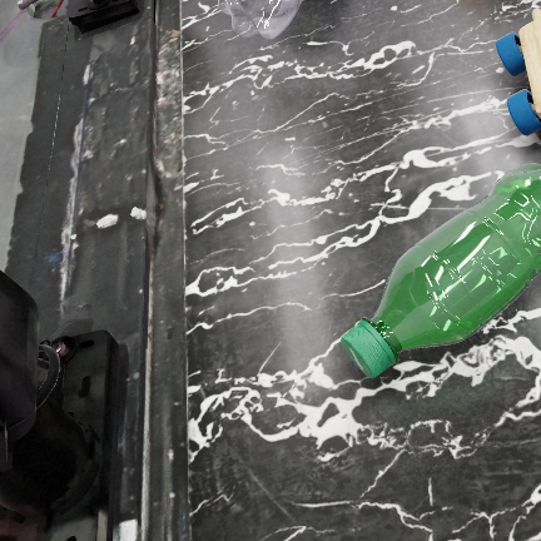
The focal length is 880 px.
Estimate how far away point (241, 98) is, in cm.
73.9
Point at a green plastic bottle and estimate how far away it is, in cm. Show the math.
Position in the image: (494, 261)
Edge pixels: (443, 223), (508, 305)
Size in pixels = sqrt((508 - 443)**2 + (305 - 223)**2) = 105 px
Actual size ~ 5.9 cm
Depth = focal length * actual size / size in pixels = 880 * 5.9 / 105 = 49.4 cm
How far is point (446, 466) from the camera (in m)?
0.474
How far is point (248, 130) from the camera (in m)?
0.709
